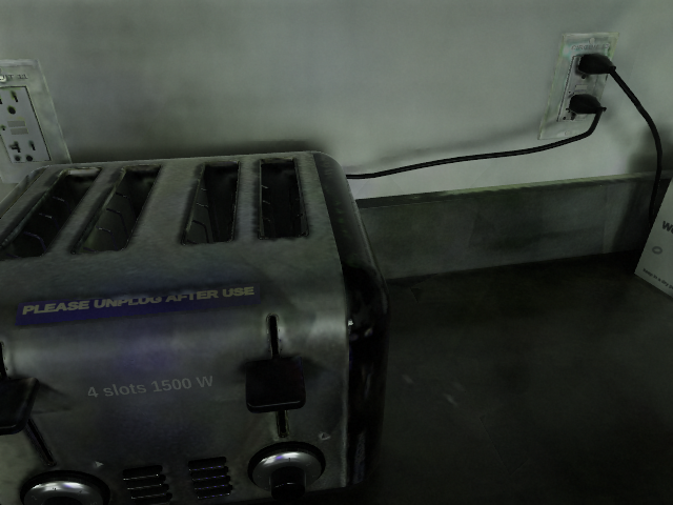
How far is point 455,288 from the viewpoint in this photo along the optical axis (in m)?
0.567

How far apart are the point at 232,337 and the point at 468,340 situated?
30.4 cm

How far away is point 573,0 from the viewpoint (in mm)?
473

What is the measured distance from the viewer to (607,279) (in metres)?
0.581

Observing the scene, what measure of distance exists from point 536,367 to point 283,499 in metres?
0.276

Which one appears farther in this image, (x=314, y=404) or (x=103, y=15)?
(x=103, y=15)

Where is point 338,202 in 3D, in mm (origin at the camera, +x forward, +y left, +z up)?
(350, -1, 36)

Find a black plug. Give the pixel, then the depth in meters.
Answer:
[595,67], 0.480 meters

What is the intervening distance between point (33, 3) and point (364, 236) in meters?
0.334

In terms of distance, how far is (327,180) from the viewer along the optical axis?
0.381 m

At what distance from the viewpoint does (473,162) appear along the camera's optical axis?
1.797 feet

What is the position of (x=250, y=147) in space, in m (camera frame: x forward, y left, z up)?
(0.490, 0.087, 0.106)

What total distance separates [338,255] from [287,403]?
9.0cm

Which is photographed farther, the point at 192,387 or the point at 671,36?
the point at 671,36

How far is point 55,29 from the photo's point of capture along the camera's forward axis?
405mm

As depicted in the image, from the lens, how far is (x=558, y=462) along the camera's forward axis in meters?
0.377

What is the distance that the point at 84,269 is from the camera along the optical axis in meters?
0.276

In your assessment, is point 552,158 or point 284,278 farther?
point 552,158
